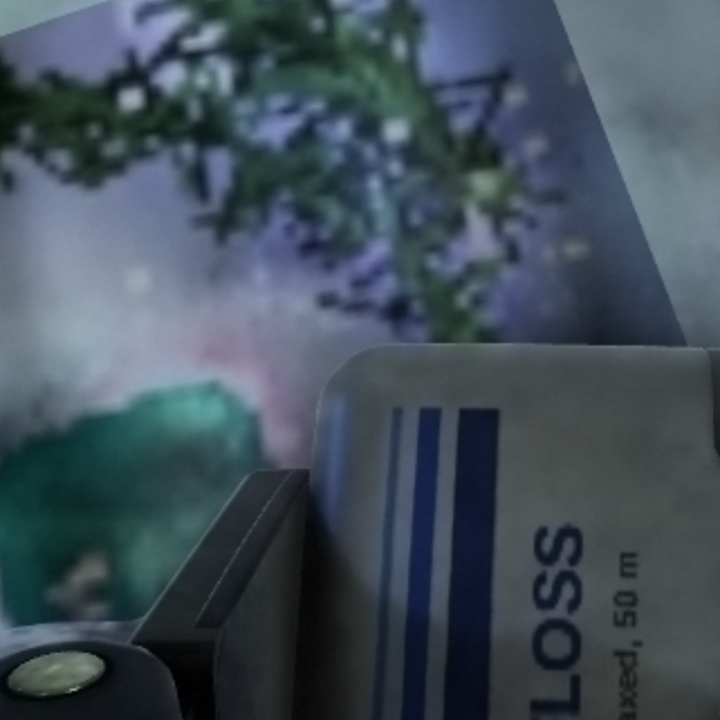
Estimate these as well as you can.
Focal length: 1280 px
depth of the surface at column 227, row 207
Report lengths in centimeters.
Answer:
14.5 cm.
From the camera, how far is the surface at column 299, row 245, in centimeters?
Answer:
14.3 cm.
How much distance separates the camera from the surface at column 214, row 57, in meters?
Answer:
0.149 m.
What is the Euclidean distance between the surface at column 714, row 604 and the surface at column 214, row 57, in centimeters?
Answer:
8.6 cm.
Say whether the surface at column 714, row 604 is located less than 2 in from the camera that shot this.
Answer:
No.
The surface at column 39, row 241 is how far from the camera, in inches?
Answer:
5.8 in.
